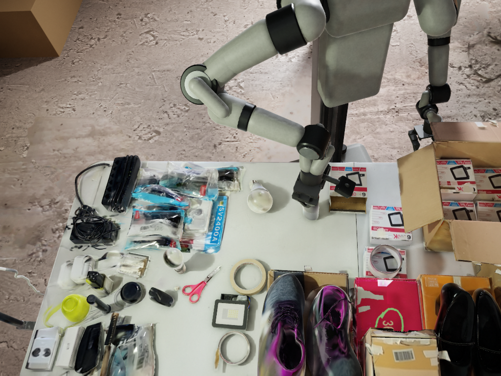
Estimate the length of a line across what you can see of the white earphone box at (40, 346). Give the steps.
Actual size ≈ 6.4 cm
Opposite edges: (32, 344), (56, 351)
Size in pixels = √((56 - 32)² + (351 - 344)²) = 25 px
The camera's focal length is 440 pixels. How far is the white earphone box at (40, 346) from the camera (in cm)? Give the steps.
Depth = focal length · actual size / size in pixels = 440 · 6.4 / 25 = 112.6 cm
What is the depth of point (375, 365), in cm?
83.6
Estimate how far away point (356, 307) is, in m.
1.044
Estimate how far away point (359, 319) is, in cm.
102.9
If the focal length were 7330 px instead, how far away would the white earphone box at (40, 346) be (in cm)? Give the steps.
Depth = focal length · actual size / size in pixels = 7330 · 6.4 / 25 = 1876.5 cm
